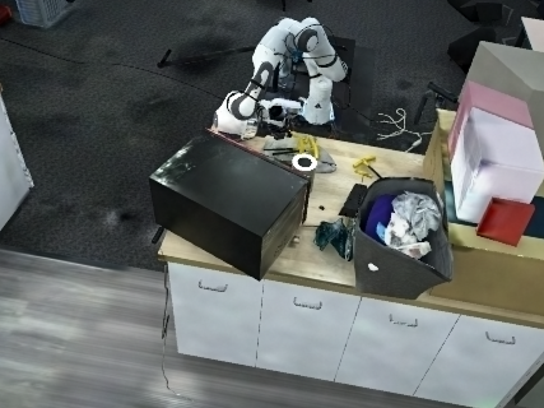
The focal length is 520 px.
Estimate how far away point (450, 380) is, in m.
2.28
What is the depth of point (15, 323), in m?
2.56
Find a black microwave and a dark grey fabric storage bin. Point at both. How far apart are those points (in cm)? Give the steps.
Black microwave: at (223, 219), depth ≈ 174.4 cm
Dark grey fabric storage bin: at (403, 267), depth ≈ 170.4 cm
Offset in the image plane ≈ 61.4 cm
Depth offset = 174.4 − 170.4 = 4.0 cm
Total distance = √(offset in the image plane² + depth offset²) = √(61.4² + 4.0²) = 61.5 cm
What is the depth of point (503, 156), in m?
1.58
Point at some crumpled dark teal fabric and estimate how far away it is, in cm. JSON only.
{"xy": [328, 232], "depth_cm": 203.8}
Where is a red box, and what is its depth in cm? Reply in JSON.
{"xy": [503, 223], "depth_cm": 163.5}
